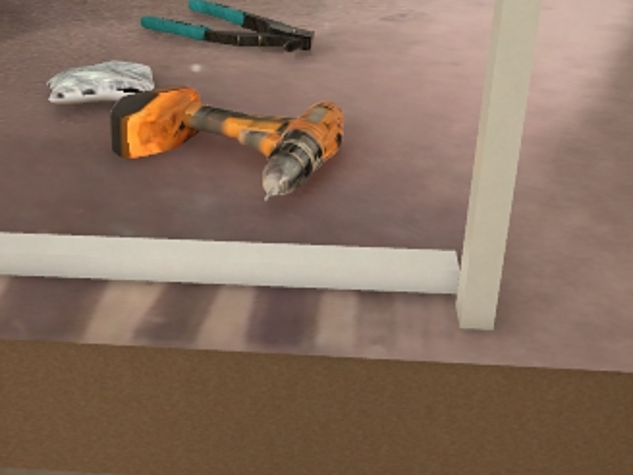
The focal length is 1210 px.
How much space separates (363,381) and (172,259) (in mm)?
212

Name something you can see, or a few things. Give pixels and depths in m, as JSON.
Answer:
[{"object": "orange cordless drill", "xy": [275, 138], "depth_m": 1.334}]

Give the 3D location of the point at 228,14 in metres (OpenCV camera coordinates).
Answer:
(-0.132, -0.334, 1.807)

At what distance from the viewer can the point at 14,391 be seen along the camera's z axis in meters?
1.066

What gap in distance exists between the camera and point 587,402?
1062mm

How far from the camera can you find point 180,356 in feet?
3.432

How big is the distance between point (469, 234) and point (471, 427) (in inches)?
6.77

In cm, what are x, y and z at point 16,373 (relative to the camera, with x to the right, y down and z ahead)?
(-26.7, 12.1, 105.8)

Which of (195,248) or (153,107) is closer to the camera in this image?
(195,248)

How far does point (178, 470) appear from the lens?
43.49 inches

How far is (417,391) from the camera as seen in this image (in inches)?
41.69

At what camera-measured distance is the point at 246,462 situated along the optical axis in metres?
1.099

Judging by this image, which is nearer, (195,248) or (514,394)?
(514,394)

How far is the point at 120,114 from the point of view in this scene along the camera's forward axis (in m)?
1.355

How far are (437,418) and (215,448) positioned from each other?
201mm

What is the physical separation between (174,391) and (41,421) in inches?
5.11

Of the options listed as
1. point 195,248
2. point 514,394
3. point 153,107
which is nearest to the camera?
point 514,394

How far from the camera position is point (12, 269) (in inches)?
44.20
